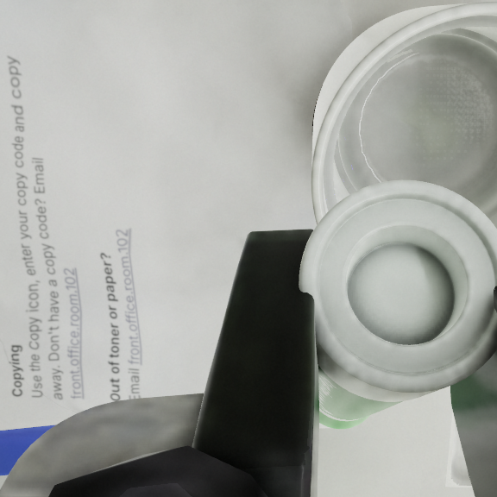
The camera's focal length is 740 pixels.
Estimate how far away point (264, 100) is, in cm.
29.4
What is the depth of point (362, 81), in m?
0.194
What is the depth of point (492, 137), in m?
0.277
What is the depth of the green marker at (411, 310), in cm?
6.1
